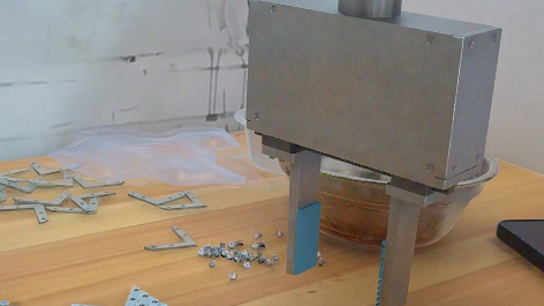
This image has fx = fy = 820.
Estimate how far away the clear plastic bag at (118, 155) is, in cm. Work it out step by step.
Actual size: about 17.4 cm
Opposite edges: (46, 155), (215, 155)
Apparent size = 215 - 46 = 169 px
Distance = focal length * actual size / apparent size = 820 * 17.4 / 169 = 84.4 cm
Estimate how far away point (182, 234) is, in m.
0.672
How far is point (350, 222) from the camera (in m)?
0.665
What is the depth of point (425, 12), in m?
1.044
